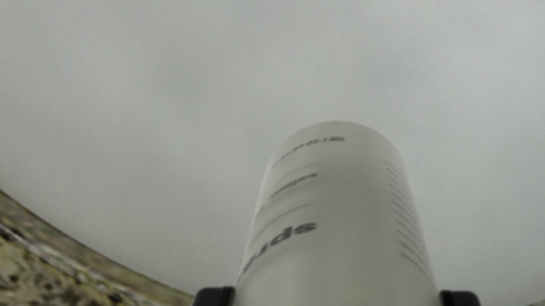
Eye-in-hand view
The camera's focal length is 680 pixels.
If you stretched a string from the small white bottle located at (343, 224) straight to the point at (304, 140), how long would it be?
roughly 4.6 centimeters

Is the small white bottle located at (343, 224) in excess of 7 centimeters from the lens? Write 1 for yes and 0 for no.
1

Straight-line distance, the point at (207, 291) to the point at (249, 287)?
roughly 0.9 centimeters

